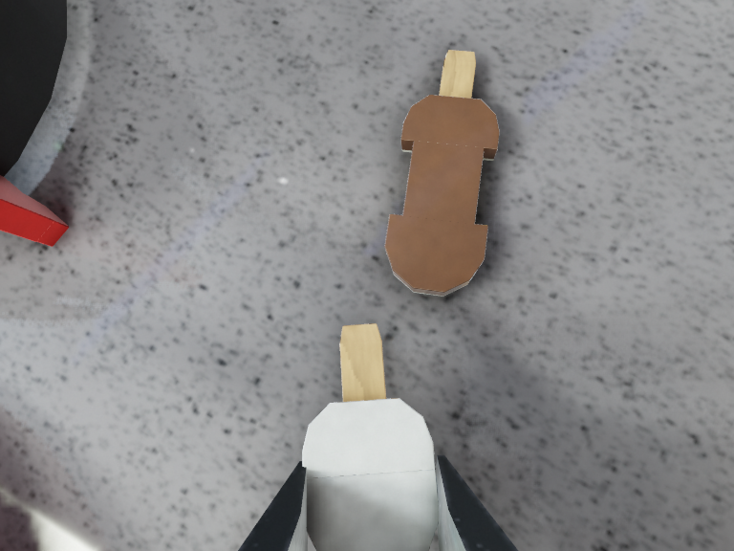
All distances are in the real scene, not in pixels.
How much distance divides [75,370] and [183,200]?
0.057m

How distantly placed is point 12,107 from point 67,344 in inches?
2.68

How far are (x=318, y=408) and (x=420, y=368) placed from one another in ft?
0.096

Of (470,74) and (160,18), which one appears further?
(160,18)

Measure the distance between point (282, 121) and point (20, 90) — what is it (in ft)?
0.238

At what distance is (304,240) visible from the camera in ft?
0.485

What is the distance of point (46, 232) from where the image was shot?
0.490 ft

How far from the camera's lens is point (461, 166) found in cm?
13.8

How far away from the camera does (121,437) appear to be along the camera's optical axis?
0.471 ft

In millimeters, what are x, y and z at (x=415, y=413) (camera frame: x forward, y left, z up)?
(104, -10, -28)

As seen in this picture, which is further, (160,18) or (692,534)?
(160,18)

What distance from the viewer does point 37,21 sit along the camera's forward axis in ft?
0.483

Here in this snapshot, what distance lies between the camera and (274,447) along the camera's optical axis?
139 millimetres

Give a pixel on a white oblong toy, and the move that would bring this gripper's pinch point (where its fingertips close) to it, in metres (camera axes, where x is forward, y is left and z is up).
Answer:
(362, 495), offset (-0.005, 0.002, 0.000)

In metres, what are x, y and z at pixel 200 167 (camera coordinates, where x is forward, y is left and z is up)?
(0.155, 0.050, 0.032)

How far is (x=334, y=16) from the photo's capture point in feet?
0.523

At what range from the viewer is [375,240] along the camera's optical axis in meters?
0.146

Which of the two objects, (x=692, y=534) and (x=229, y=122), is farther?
(x=229, y=122)
